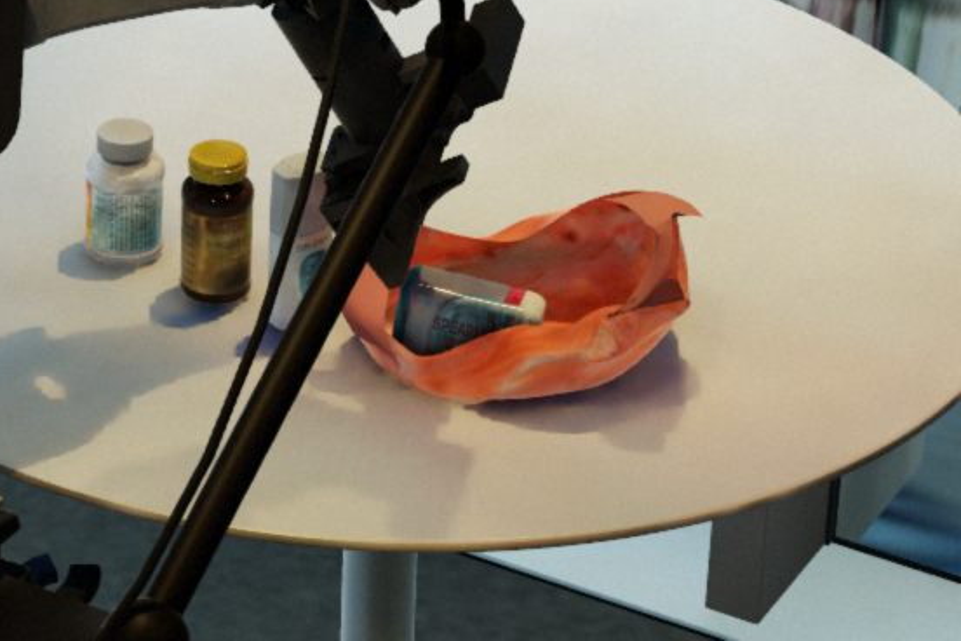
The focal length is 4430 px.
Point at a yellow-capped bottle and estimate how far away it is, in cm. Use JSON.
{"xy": [230, 215], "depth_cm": 301.1}
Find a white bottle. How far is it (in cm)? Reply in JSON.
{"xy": [126, 187], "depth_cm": 305.6}
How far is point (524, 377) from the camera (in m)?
2.919
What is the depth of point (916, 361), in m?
3.007
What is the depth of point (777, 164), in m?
3.248
